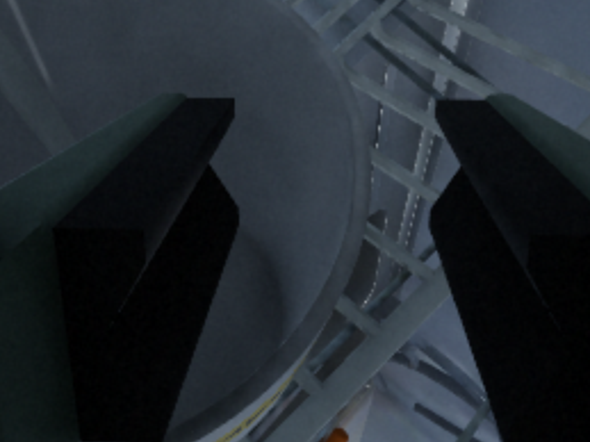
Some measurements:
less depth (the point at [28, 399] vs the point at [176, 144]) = The point at [28, 399].
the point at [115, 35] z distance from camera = 0.12 meters.
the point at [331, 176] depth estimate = 0.11 meters.
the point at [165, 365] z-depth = 0.06 meters.
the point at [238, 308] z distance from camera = 0.16 meters.
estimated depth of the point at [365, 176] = 0.09 meters.
